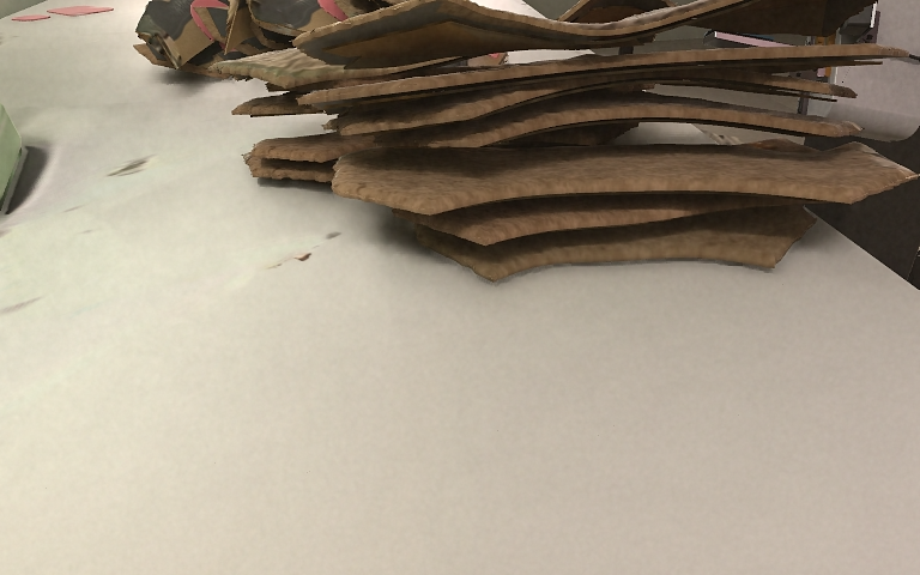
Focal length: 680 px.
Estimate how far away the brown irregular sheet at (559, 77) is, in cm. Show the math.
Physical size: about 31.9 cm
Edge pixels: (298, 103), (890, 45)
Apparent size = sqrt((890 - 298)^2 + (103 - 45)^2) = 595 px
Depth = focal length * physical size / apparent size = 680 * 31.9 / 595 = 36.5 cm
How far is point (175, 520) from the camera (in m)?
0.264
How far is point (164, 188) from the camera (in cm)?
55.6
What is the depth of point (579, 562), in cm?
24.2
